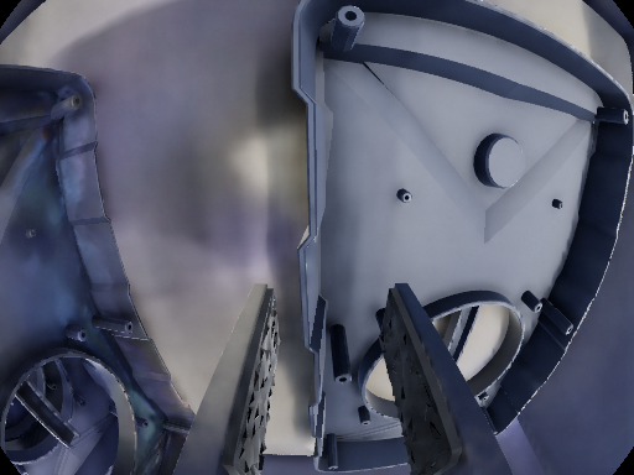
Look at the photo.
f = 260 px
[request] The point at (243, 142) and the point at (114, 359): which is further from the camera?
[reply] The point at (114, 359)
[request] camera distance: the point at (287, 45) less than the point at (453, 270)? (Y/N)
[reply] Y
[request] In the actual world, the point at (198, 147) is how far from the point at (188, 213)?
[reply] 28 millimetres
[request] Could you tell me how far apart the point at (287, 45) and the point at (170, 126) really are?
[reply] 56 millimetres
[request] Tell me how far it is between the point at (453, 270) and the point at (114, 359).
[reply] 206 millimetres
